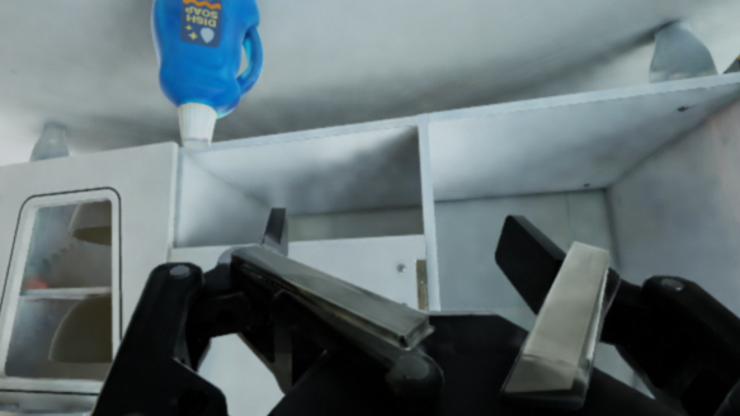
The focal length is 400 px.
Prompt: What is the separation between the fingertips and the blue detergent bottle at <221, 22> in metres?
Response: about 0.189 meters

Prompt: How far must the fingertips go to be at point <272, 202> in metres?
Response: about 0.442 meters

Prompt: Which sits nearest the claw tips: point <122, 291> or point <562, 175>?
Response: point <122, 291>

